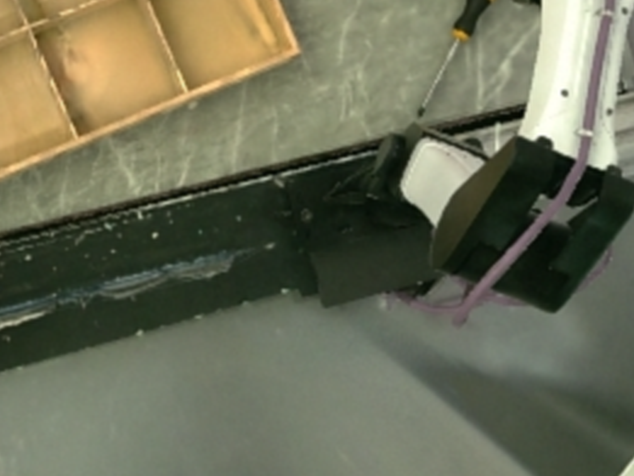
(1) Kindly provide the distance between the surface at (8, 261) and the screwdriver @ (477, 1). [metres]
Solution: That's roughly 0.52 m.
(2) What distance is the screwdriver @ (477, 1) from the camera at? [metres]
Solution: Its depth is about 1.28 m.
(3) At what distance from the camera does the surface at (93, 173) appear? [metres]
Solution: Depth: 1.22 m.
